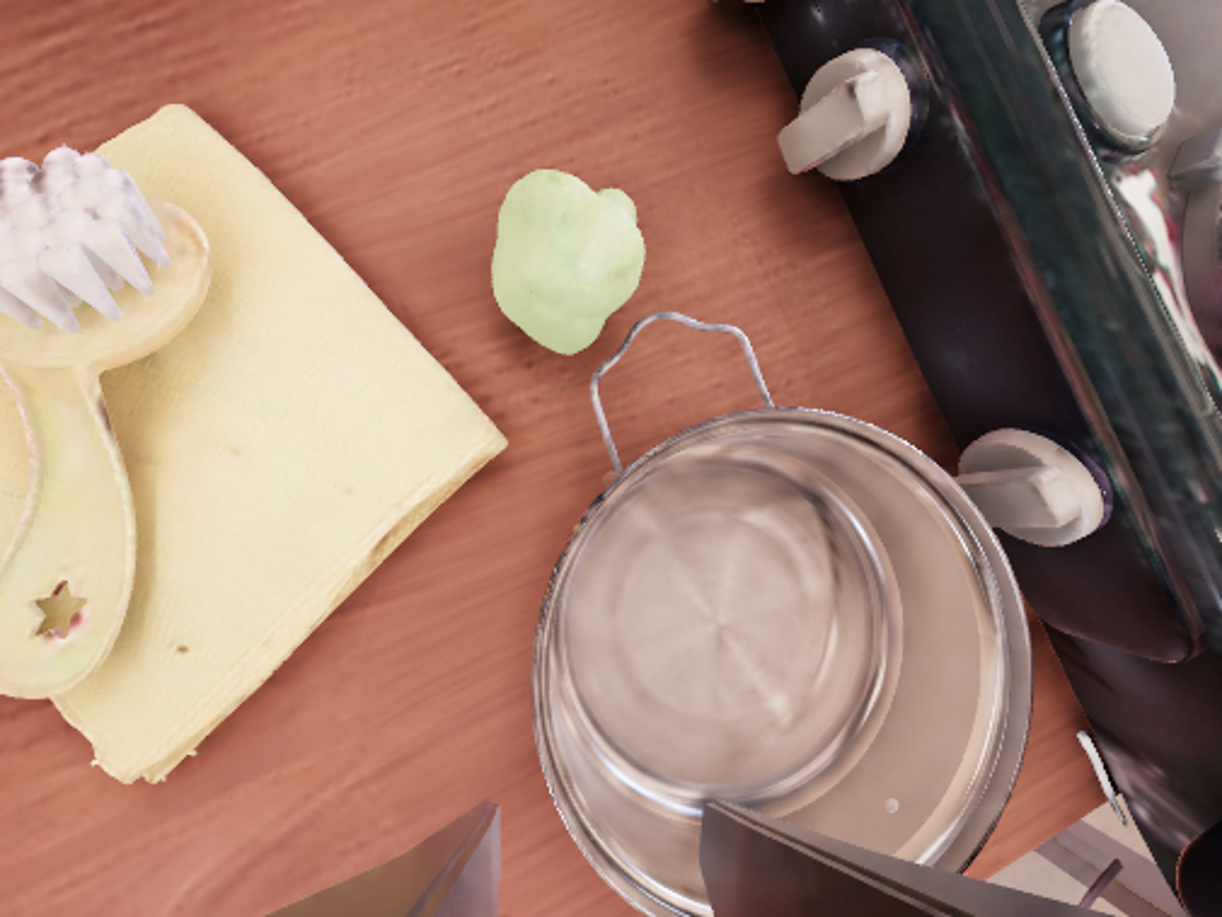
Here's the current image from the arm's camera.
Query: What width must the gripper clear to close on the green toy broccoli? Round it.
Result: Around 3cm, I'd say.
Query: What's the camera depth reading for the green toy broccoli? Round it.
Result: Approximately 11cm.
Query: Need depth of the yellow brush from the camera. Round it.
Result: Its depth is about 9cm.
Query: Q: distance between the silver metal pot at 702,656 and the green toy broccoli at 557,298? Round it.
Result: Looks like 9cm.
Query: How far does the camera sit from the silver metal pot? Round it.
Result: Approximately 13cm.
